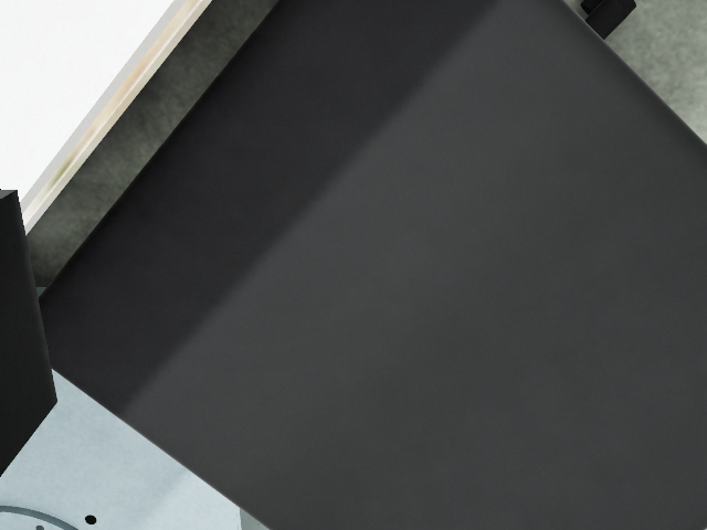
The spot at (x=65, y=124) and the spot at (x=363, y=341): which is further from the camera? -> the spot at (x=363, y=341)
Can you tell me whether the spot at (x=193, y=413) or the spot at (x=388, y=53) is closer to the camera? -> the spot at (x=388, y=53)
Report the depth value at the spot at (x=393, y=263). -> 482mm
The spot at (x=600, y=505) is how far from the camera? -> 536mm
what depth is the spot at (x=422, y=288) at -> 487mm
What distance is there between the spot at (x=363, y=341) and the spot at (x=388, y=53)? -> 180mm
